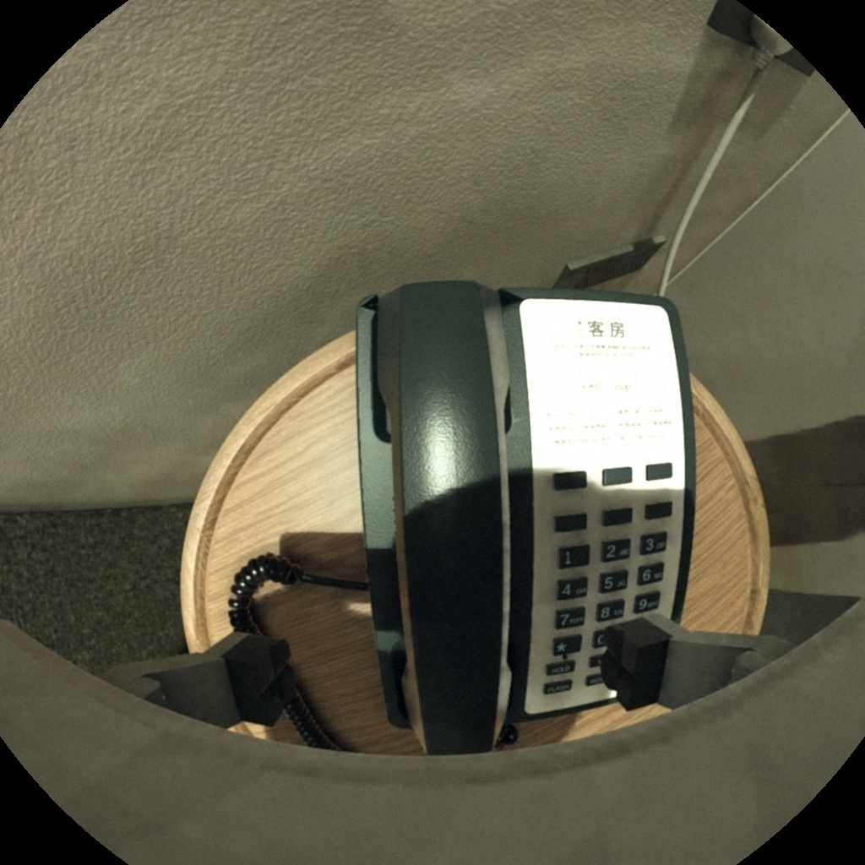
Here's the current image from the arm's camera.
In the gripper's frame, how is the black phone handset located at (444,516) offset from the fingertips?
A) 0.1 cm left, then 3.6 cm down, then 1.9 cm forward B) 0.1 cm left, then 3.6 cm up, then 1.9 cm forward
B
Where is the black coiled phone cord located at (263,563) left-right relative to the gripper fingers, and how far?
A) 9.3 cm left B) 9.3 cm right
A
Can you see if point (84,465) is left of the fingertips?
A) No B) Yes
B
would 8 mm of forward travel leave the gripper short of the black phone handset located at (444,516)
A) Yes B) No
A
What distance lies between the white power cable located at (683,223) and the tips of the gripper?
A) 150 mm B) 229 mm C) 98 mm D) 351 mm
D
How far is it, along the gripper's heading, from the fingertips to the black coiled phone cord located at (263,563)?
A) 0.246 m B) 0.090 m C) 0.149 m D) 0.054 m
B
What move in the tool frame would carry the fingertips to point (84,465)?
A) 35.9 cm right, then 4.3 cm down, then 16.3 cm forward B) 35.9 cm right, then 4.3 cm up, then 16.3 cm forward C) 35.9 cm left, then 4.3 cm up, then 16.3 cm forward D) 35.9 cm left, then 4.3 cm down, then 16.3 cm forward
C
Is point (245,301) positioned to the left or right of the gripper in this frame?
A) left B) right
A
